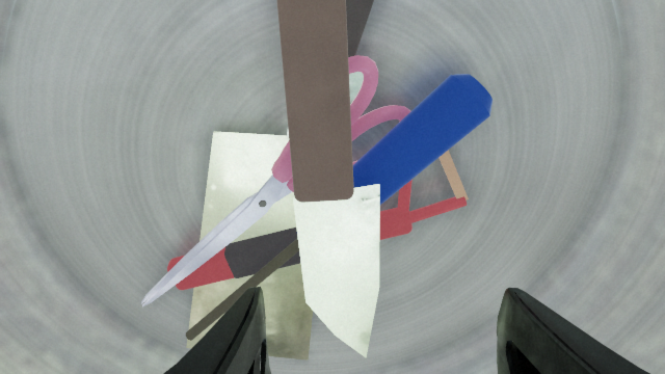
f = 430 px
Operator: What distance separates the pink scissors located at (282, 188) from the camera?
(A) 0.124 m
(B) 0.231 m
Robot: (B)
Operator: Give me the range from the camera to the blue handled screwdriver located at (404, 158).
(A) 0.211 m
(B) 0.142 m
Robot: (A)
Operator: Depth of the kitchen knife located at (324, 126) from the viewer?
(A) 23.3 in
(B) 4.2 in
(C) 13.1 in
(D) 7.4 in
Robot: (D)
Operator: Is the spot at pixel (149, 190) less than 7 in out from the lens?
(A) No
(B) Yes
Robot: (A)
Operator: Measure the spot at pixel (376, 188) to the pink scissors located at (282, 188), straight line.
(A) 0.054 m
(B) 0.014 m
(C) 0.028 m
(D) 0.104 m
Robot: (A)
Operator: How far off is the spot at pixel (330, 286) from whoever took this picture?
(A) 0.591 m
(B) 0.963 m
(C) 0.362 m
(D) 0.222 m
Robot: (D)
